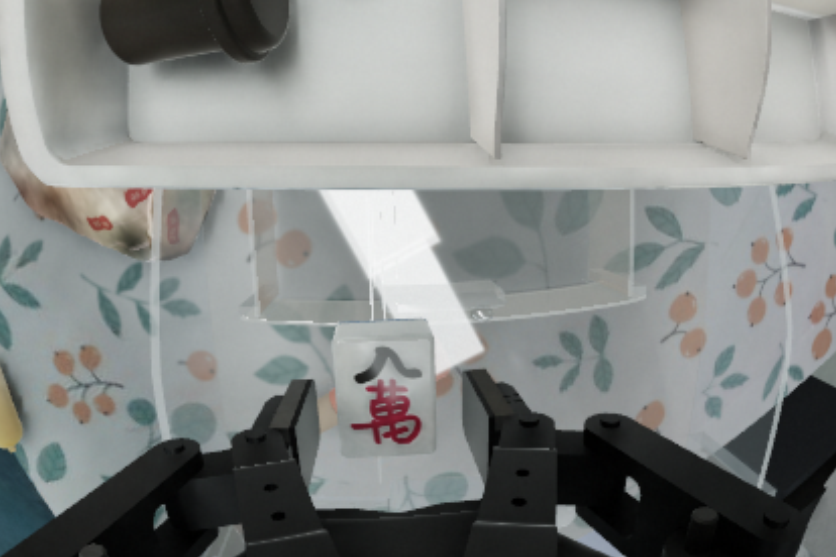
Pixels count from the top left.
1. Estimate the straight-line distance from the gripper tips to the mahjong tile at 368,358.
0.7 inches.
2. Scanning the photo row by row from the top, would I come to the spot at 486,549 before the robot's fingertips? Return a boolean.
False.
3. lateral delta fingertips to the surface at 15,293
10.4 inches left, approximately.
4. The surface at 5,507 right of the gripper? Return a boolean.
false
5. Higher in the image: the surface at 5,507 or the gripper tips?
The gripper tips are higher in the image.
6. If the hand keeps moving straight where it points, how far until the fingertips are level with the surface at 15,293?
About 6.2 inches.
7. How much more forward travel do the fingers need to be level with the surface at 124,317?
Roughly 6.2 inches ahead of the tips.
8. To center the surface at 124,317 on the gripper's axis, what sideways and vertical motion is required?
Move the gripper 6.7 inches left and 0.5 inches down.
